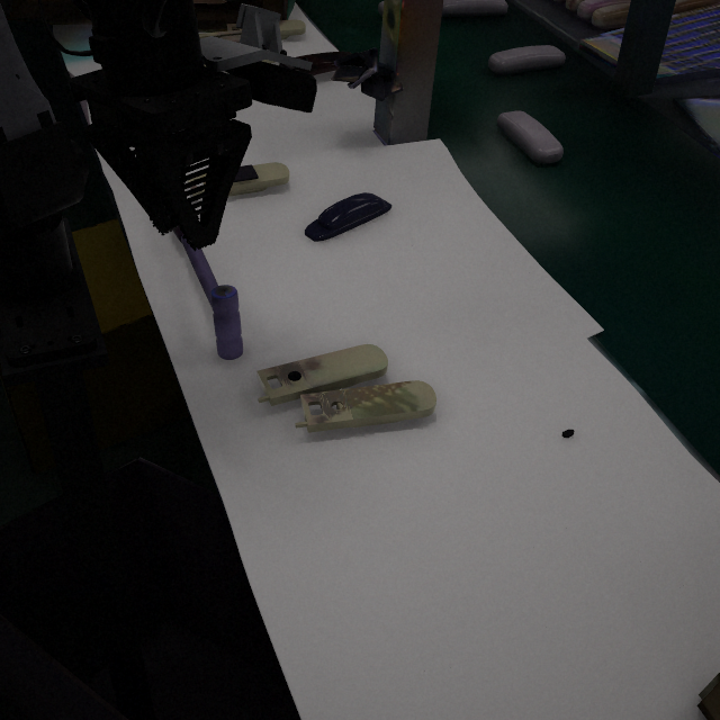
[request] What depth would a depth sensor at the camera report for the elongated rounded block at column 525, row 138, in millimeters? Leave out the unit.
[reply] 1028
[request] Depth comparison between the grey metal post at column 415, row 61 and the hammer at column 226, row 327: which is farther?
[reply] grey metal post
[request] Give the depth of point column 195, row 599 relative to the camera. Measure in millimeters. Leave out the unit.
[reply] 1369
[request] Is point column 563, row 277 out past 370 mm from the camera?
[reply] yes
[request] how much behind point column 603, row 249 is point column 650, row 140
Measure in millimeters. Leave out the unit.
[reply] 169
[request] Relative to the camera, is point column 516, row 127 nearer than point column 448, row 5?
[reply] yes
